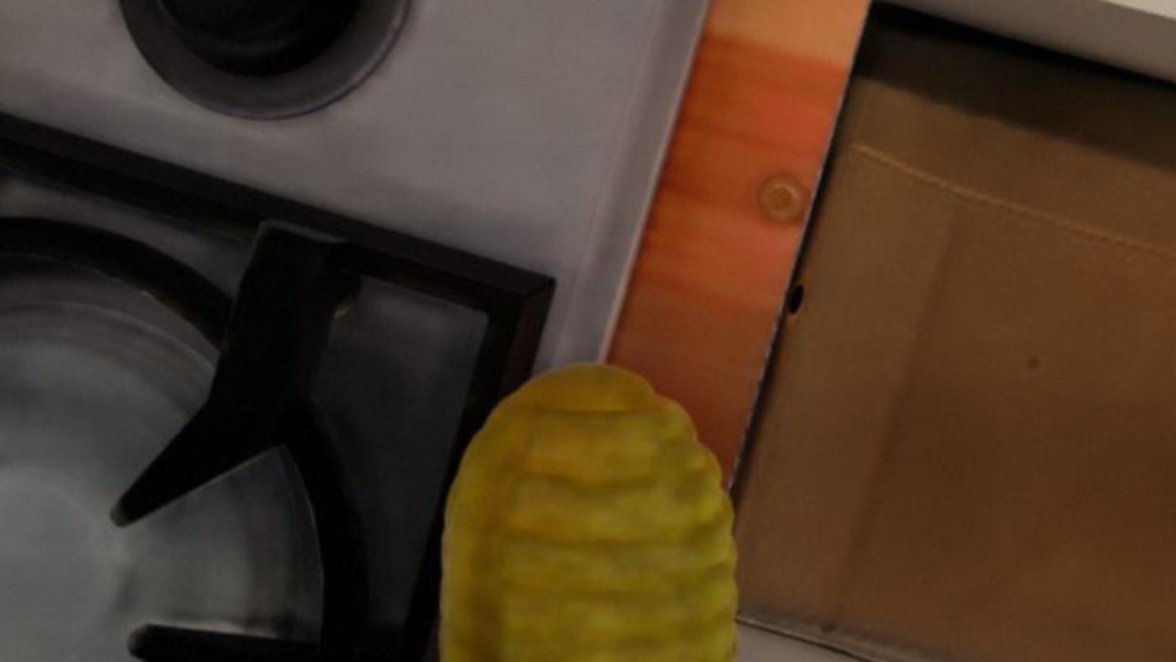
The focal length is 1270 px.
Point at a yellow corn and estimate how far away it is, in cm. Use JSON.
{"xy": [551, 522], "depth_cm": 11.7}
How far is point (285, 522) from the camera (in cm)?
20.6
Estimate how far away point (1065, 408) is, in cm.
29.1
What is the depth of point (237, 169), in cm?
20.7
